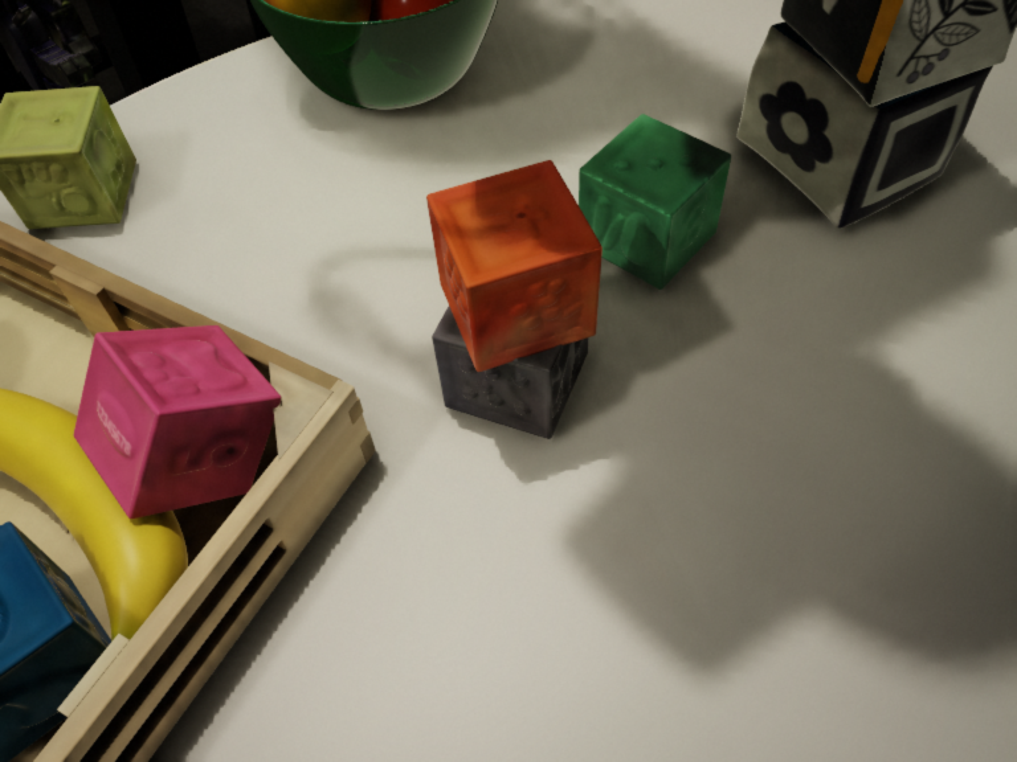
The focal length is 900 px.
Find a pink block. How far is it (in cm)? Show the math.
Pixel: (166, 450)
Endpoints: (171, 328), (183, 507)
Apparent size = sqrt((183 - 171)^2 + (507 - 328)^2) = 179 px
True size ≈ 7.4 cm
Distance = focal length * true size / apparent size = 900 * 7.4 / 179 = 37.2 cm
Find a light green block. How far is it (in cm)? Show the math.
Pixel: (43, 130)
Endpoints: (62, 88), (71, 226)
Apparent size = sqrt((71 - 62)^2 + (226 - 88)^2) = 138 px
True size ≈ 7.4 cm
Distance = focal length * true size / apparent size = 900 * 7.4 / 138 = 48.3 cm
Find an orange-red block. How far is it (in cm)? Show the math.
Pixel: (534, 242)
Endpoints: (492, 176), (548, 350)
Apparent size = sqrt((548 - 492)^2 + (350 - 176)^2) = 183 px
True size ≈ 7.4 cm
Distance = focal length * true size / apparent size = 900 * 7.4 / 183 = 36.4 cm
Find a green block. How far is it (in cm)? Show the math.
Pixel: (638, 173)
Endpoints: (613, 263), (685, 132)
Apparent size = sqrt((685 - 613)^2 + (263 - 132)^2) = 149 px
True size ≈ 7.4 cm
Distance = focal length * true size / apparent size = 900 * 7.4 / 149 = 44.7 cm
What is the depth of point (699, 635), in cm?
35.8
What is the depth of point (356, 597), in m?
0.37
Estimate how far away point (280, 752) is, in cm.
33.9
